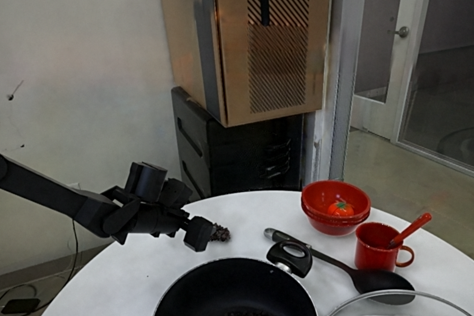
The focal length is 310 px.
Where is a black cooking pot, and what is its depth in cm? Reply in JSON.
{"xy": [256, 294], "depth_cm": 58.8}
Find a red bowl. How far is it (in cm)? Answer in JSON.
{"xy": [324, 193], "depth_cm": 82.7}
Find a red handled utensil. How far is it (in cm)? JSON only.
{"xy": [423, 221], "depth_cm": 56.5}
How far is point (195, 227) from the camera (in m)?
0.595
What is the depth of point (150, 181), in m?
0.547
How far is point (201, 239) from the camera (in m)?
0.589
